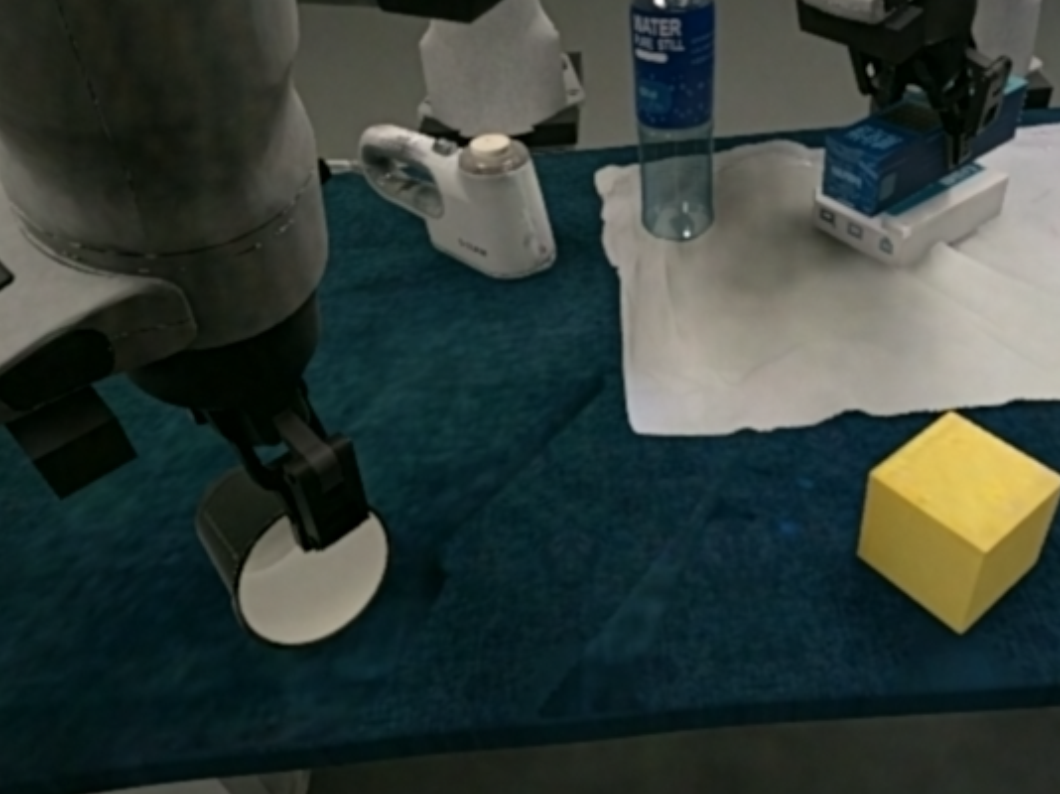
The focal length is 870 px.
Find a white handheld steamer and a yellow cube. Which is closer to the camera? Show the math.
White handheld steamer: at (507, 225), depth ≈ 71.2 cm
Yellow cube: at (977, 507), depth ≈ 43.6 cm
Comparison: 43.6 < 71.2
Answer: yellow cube
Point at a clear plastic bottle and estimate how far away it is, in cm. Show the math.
Pixel: (671, 213)
Edge pixels: (635, 105), (714, 105)
Size in the image = 714 − 635 = 79 px
Physical size ≈ 6.2 cm
Depth = focal length × physical size ÷ size in the image = 870 × 6.2 ÷ 79 = 68.3 cm
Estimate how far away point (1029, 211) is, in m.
0.764
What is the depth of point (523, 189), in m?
0.703
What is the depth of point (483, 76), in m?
0.891
